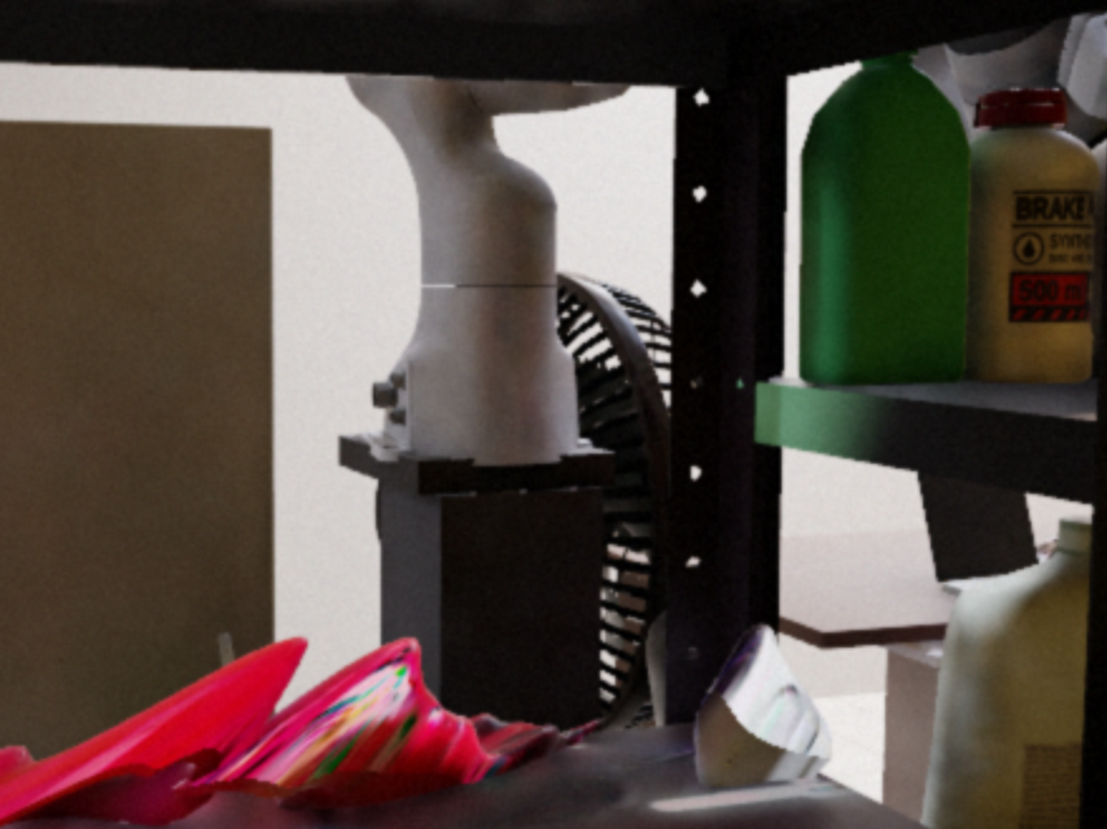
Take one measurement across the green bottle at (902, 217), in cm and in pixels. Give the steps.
True span ≈ 8.3 cm
Edge pixels: (799, 217), (967, 217)
Apparent span = 967 − 799 = 168 px
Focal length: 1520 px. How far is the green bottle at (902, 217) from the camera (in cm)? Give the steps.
Distance from the camera = focal length × true span / apparent span = 1520 × 8.3 / 168 = 75.1 cm
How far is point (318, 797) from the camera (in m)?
0.702
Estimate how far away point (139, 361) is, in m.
1.428
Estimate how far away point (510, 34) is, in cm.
78.1
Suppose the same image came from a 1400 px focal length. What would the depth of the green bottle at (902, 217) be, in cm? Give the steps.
Distance from the camera = focal length × true span / apparent span = 1400 × 8.3 / 168 = 69.2 cm
